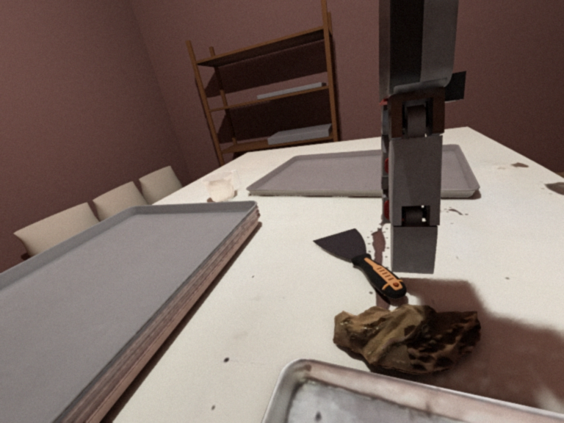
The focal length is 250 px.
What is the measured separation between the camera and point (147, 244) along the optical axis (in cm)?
57.8

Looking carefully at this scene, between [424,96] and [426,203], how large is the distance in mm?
83

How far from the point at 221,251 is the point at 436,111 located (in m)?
0.41

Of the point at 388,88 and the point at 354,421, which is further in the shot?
the point at 354,421

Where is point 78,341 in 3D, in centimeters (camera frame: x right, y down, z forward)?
(-28.1, 17.9, 33.9)

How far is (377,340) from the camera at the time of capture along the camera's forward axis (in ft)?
0.86

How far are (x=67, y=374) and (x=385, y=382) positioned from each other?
35.9 centimetres

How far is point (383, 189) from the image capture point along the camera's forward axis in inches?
13.13

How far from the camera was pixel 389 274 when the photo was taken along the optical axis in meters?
0.36

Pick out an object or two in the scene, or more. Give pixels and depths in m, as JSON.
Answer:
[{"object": "grey tray", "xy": [328, 181], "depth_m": 0.852}, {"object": "translucent measuring jug", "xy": [218, 183], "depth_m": 0.825}, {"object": "brown crumpled cloth", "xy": [405, 350], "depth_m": 0.254}, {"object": "black scraper spatula", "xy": [341, 247], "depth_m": 0.476}]

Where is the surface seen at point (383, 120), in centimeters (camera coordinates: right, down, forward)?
(11.9, -10.7, 28.7)

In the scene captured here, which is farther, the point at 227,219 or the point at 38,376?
the point at 227,219

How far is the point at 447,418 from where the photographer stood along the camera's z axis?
21.8 centimetres

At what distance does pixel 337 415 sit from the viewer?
0.24m

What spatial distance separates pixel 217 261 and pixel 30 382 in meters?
0.27

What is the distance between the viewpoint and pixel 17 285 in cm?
51.2

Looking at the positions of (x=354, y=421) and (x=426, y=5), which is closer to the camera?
(x=426, y=5)

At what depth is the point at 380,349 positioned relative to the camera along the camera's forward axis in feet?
0.84
